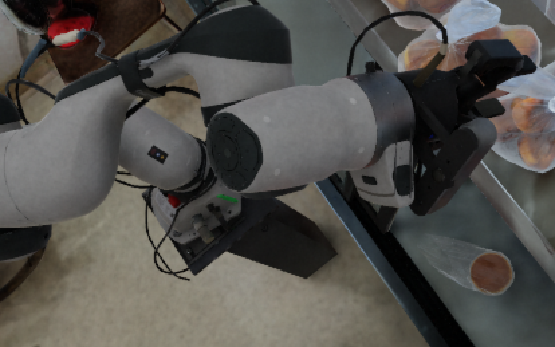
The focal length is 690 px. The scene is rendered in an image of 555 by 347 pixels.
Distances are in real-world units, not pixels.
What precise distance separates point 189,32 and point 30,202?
0.249 meters

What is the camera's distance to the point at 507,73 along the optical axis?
2.307 feet

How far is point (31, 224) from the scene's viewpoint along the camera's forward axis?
767 mm

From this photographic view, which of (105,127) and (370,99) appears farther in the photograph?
(105,127)

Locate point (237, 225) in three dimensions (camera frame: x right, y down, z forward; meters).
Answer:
(-0.084, 0.113, 1.476)

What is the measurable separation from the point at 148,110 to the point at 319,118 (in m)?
0.636

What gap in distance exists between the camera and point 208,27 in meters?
0.654

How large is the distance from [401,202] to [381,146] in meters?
0.065

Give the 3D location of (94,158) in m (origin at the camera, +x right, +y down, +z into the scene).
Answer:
(-0.190, -0.014, 0.728)

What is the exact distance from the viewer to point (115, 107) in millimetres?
726

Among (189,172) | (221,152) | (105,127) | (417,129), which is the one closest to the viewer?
(221,152)

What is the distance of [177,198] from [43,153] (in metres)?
0.662

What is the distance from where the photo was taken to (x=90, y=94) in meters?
0.711

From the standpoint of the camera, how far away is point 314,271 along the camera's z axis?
218.6cm

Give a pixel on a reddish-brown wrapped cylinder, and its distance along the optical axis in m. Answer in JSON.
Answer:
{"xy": [489, 265], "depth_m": 1.260}

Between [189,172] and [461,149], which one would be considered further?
[189,172]

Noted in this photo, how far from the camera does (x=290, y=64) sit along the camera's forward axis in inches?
26.91

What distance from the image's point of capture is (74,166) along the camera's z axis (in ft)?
2.356
